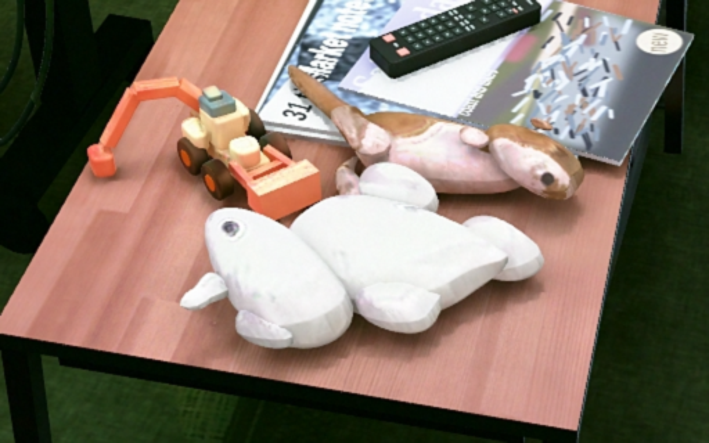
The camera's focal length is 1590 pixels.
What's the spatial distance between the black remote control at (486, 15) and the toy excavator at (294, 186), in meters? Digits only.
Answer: 0.27
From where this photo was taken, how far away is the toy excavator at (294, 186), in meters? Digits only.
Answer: 1.28
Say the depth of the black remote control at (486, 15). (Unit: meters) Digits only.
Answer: 1.43
